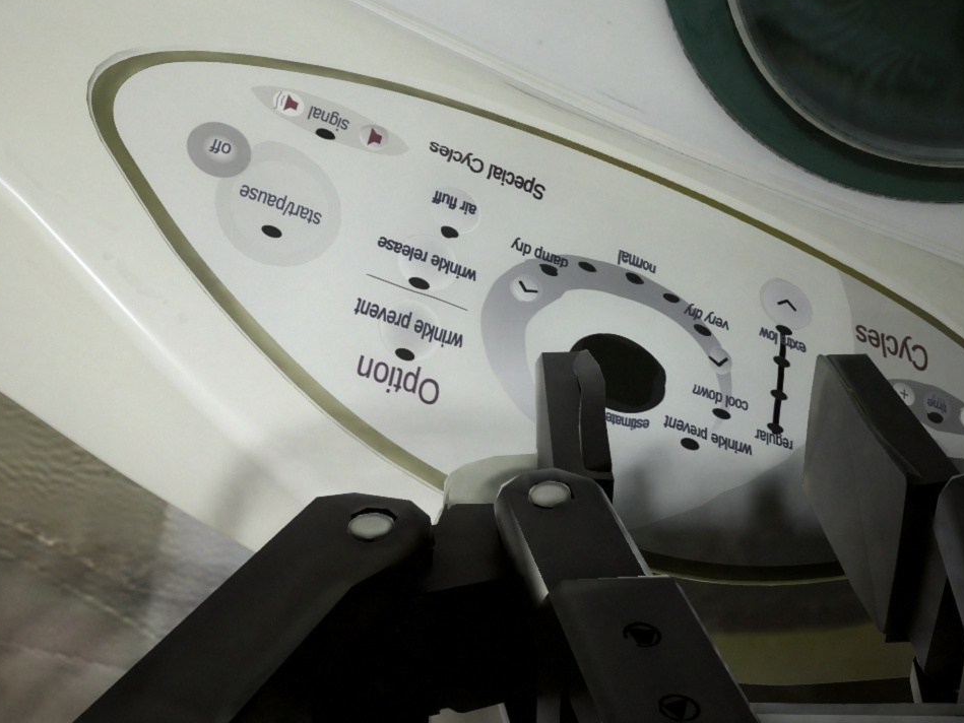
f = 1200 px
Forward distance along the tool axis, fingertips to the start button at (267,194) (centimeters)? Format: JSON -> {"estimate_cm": 19.8}
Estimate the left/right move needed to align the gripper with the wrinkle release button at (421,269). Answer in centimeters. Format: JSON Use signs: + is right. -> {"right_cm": -4.7}
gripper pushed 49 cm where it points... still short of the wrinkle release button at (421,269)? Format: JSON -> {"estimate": false}
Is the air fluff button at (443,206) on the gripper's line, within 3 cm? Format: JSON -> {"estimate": false}
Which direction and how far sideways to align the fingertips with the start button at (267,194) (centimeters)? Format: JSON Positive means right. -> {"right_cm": -9.3}
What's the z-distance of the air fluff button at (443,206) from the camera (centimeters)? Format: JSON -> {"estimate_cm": 38.4}
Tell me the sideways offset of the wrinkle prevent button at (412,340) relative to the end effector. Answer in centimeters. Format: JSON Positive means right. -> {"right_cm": -4.9}
